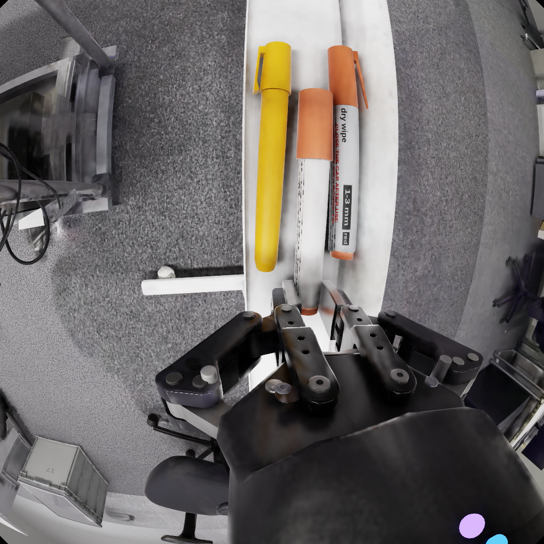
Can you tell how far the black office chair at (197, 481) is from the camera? It's about 27.5 inches away.
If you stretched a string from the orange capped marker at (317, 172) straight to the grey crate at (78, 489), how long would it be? About 80.4 inches.
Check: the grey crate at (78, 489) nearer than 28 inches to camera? no
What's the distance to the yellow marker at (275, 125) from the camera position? 4.9 inches from the camera.
